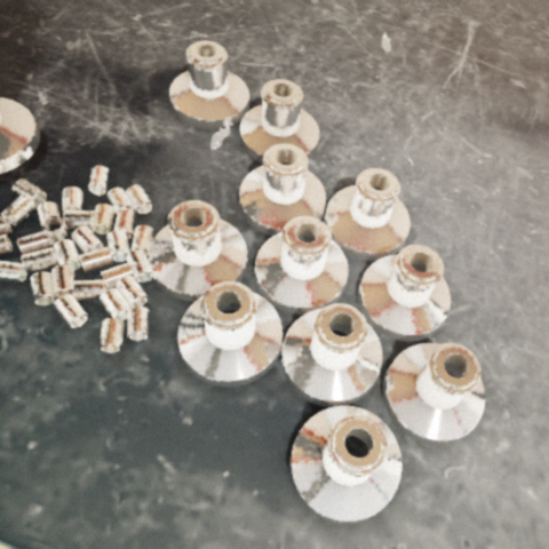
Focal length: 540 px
breadth of the chrome fitting at (208, 333):
56 mm
viewer distance to the chrome fitting at (208, 333):
275 mm
